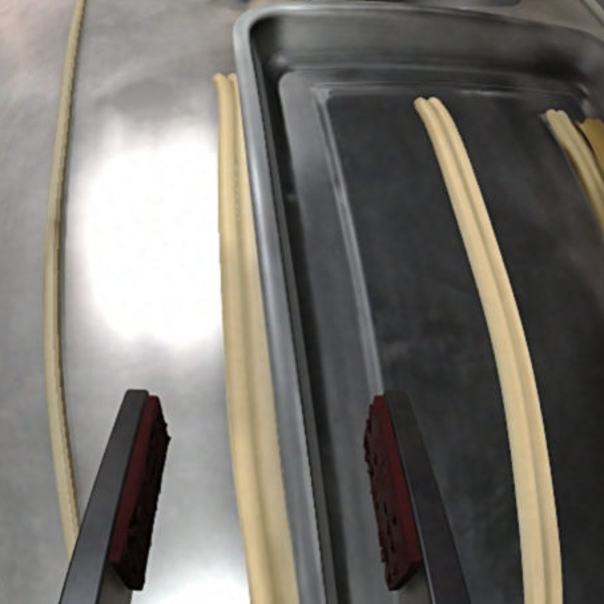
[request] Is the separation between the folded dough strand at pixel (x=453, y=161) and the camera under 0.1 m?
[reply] No.
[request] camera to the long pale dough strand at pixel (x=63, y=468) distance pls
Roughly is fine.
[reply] ~0.19 m.
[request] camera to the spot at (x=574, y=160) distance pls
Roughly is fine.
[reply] ~0.27 m.
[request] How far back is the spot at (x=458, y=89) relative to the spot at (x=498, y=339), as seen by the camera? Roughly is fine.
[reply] ~0.07 m.
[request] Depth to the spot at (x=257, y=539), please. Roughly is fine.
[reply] ~0.19 m.
